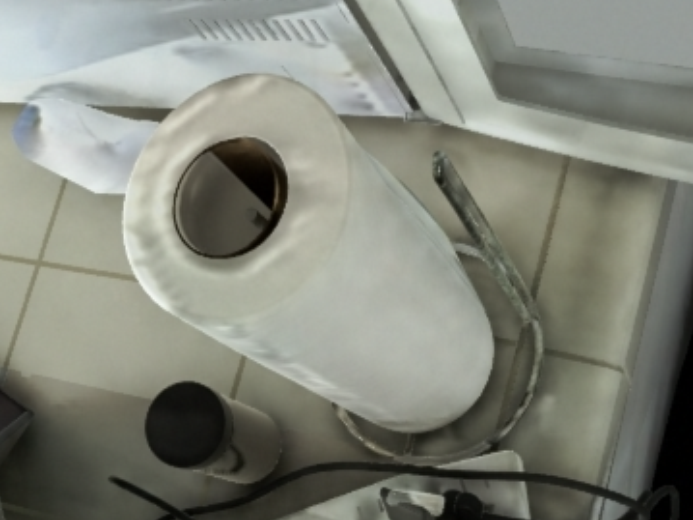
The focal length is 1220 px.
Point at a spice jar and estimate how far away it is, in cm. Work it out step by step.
Location: (188, 426)
Endpoints: (200, 472), (226, 396)
Apparent size = √((226 − 200)² + (472 − 396)²) = 80 px
Real size ≈ 4.1 cm
Depth = focal length × real size / apparent size = 1220 × 4.1 / 80 = 62.5 cm
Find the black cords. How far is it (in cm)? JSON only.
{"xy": [556, 480], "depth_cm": 60.2}
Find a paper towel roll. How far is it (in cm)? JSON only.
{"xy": [284, 188], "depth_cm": 42.1}
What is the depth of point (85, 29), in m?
0.66
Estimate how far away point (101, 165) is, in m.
0.73
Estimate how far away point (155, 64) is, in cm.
68.8
